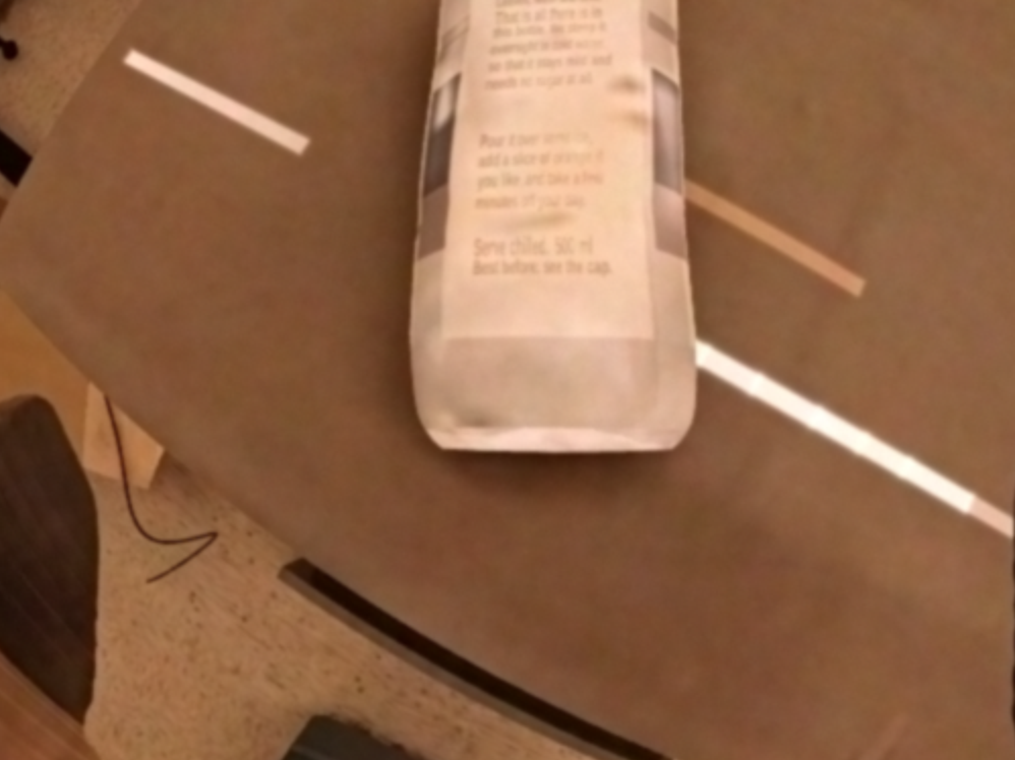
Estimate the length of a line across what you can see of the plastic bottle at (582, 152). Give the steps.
True size ≈ 5.7 cm
Endpoints: (423, 152), (682, 152)
Size in pixels = 682 - 423 = 259 px
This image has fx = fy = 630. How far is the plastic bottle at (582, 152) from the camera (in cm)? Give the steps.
Distance from the camera = focal length · true size / size in pixels = 630 · 5.7 / 259 = 13.9 cm
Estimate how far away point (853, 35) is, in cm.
20.1
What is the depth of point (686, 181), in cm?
18.9
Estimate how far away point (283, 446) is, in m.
0.17
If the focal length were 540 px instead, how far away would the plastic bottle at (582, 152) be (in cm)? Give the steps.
Distance from the camera = focal length · true size / size in pixels = 540 · 5.7 / 259 = 11.9 cm
